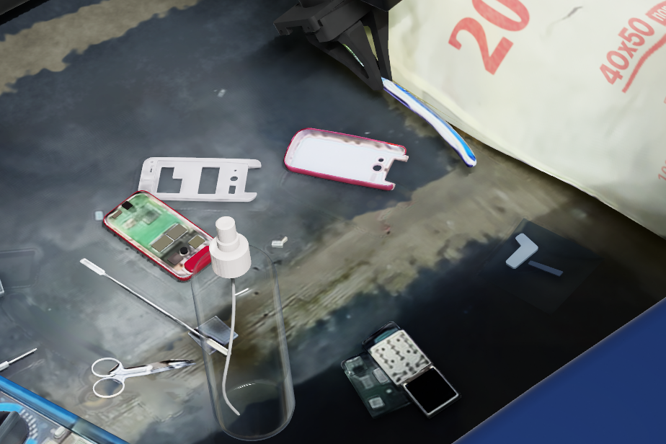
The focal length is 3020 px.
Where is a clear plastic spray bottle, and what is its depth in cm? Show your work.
Position in the image: (239, 313)
Endpoints: (201, 350), (286, 338)
Apparent span = √((286 - 201)² + (350 - 338)²) = 86 px
Actual span ≈ 6.8 cm
Depth = focal length × actual span / apparent span = 3020 × 6.8 / 86 = 238.8 cm
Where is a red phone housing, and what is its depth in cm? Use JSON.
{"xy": [162, 232], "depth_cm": 264.0}
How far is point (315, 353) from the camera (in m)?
2.54
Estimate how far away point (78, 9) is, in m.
2.88
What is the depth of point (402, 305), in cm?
256.5
